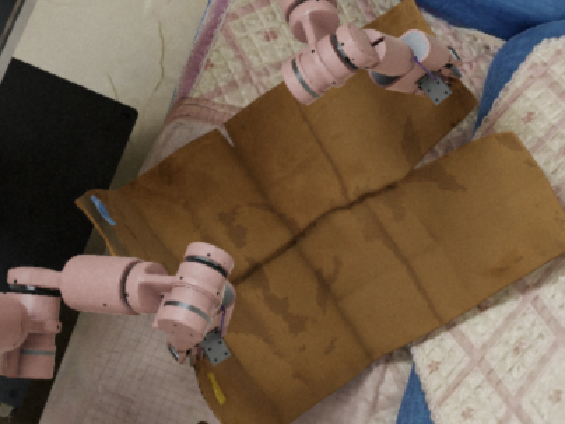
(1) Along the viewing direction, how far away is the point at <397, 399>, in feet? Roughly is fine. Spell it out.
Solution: eight feet
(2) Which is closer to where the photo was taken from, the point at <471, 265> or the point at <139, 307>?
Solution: the point at <139, 307>
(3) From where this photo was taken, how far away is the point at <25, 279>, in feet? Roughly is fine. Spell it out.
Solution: six feet
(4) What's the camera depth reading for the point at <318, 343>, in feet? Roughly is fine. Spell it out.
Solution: eight feet
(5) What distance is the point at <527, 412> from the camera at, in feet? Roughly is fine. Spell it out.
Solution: seven feet
